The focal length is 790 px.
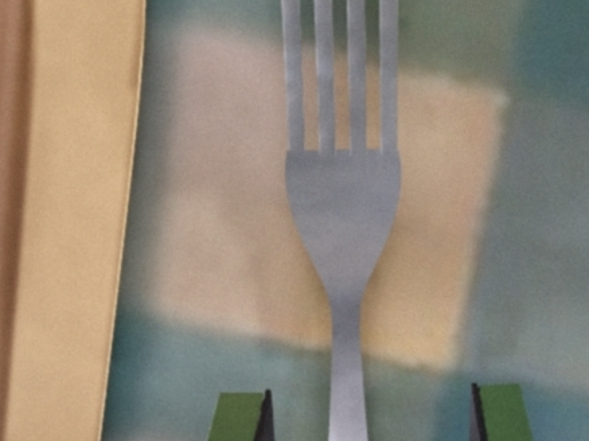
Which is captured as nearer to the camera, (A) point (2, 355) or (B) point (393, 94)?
(B) point (393, 94)

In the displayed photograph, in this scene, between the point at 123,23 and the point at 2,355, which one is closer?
the point at 123,23

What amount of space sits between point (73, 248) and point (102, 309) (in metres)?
0.014

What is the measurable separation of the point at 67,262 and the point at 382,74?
0.071 m

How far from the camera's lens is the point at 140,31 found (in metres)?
0.143

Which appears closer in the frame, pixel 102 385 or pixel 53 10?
pixel 53 10

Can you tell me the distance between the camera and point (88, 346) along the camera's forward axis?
0.162 meters

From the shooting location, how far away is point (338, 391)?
0.158 metres

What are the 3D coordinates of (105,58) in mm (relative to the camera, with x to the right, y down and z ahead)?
(-34, -30, 145)

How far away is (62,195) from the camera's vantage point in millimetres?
154

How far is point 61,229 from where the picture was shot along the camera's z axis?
156 mm

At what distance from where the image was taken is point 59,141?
0.494ft

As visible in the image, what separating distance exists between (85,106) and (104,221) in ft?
0.072

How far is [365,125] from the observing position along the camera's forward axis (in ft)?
0.478

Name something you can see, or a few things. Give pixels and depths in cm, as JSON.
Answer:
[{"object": "silver fork", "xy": [339, 229], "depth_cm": 15.1}]

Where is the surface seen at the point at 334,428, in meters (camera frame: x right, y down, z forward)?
(0.008, 0.042, 0.160)

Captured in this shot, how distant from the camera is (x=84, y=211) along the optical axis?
0.154 metres
